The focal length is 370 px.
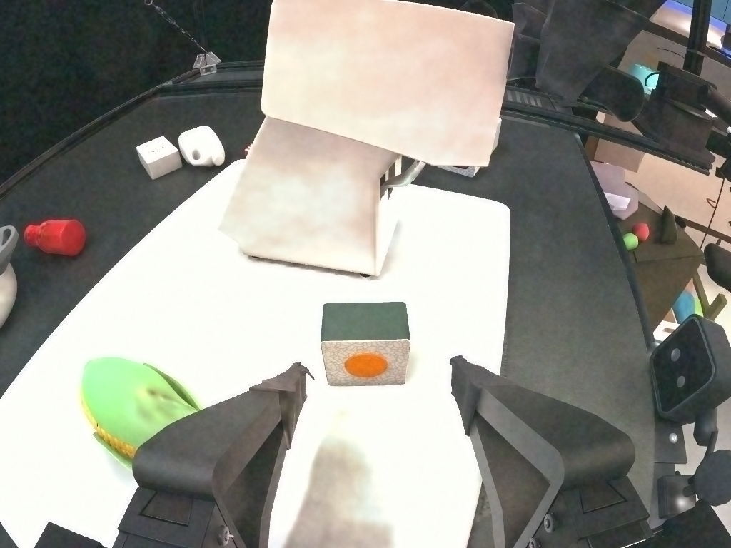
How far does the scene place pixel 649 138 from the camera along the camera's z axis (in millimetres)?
424

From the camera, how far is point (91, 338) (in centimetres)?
18.6

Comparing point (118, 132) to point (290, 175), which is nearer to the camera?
point (290, 175)

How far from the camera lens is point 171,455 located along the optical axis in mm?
64

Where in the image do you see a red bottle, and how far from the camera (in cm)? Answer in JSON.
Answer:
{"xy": [68, 245], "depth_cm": 24.0}

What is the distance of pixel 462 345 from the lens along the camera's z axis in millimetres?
187

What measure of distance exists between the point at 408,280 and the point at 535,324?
0.081 m

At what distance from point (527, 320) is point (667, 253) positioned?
589 mm

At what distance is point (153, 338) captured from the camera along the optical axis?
0.620 ft

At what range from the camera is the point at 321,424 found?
0.156m

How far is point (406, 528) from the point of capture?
122 millimetres

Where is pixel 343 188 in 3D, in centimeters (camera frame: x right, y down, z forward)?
(-1.1, -4.2, 18.2)

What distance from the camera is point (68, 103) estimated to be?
1.414ft

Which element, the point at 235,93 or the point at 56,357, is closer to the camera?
the point at 56,357

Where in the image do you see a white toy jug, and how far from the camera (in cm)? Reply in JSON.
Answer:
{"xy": [205, 148], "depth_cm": 33.8}

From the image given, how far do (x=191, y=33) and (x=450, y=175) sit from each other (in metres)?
0.725

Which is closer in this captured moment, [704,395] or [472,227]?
[704,395]

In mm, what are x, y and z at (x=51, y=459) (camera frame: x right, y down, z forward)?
(-163, 96, 128)

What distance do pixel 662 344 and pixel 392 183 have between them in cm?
17.9
